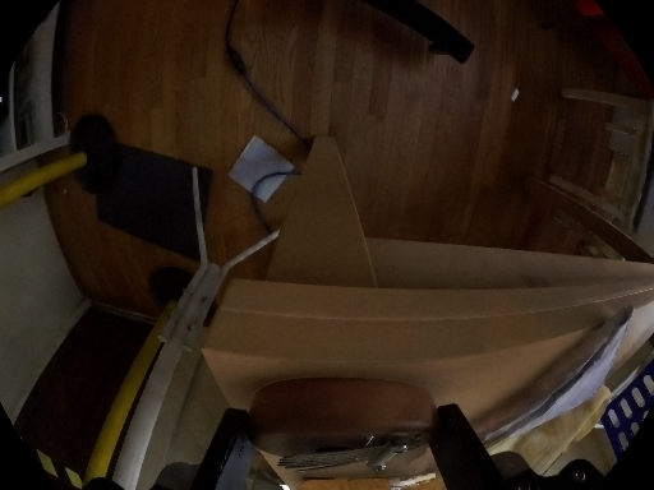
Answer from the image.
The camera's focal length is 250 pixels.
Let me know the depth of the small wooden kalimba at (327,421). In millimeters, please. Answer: Around 55 mm
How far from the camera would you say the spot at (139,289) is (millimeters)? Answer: Around 1036 mm
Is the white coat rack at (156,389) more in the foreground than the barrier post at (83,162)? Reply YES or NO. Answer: YES
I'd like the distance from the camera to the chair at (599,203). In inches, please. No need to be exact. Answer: Around 19 in
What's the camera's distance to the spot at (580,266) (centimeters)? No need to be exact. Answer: Around 16 cm
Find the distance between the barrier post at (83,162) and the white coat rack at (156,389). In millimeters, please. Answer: Around 949 mm
